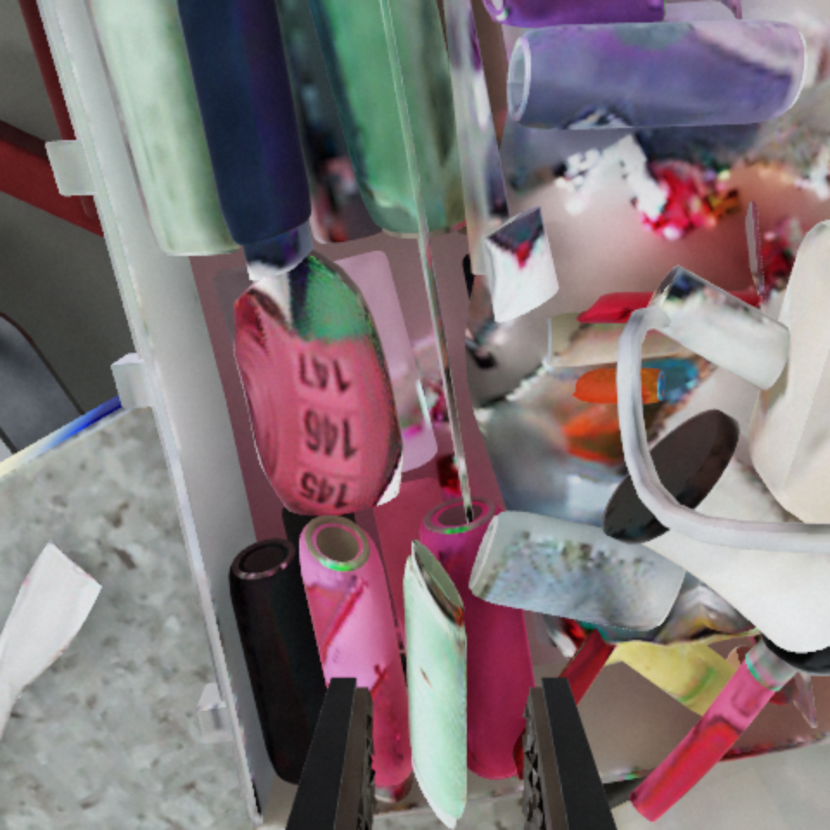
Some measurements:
Q1. Gripper-frame vertical error to the purple spool @ (715, 80) in centimeters?
A1. Up: 10.3 cm

Q2. Quick one: in the hand's frame, is the translucent container @ (557, 580) up or down from the tool line, and how far in centimeters?
A2. Up: 1.9 cm

Q3. What side-to-side motion aligns the claw with the spot at (415, 7) in centimeters?
A3. Left: 0.5 cm

